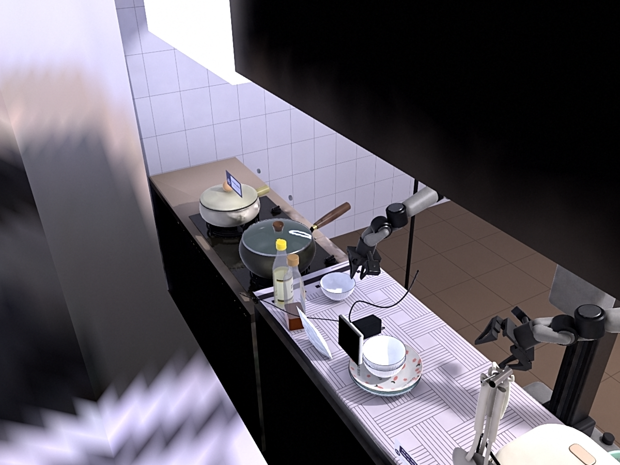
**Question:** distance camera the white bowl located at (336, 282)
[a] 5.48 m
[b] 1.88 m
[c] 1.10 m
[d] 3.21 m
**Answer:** [b] 1.88 m

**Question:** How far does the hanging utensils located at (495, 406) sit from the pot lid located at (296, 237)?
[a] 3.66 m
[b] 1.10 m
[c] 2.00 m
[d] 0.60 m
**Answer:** [b] 1.10 m

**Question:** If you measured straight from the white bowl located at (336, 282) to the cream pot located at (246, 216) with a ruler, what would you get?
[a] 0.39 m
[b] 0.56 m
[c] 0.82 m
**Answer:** [b] 0.56 m

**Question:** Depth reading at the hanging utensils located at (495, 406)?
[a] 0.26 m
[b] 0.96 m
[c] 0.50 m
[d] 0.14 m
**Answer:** [b] 0.96 m

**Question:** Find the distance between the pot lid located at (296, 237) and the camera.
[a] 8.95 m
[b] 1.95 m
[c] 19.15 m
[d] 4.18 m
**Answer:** [b] 1.95 m

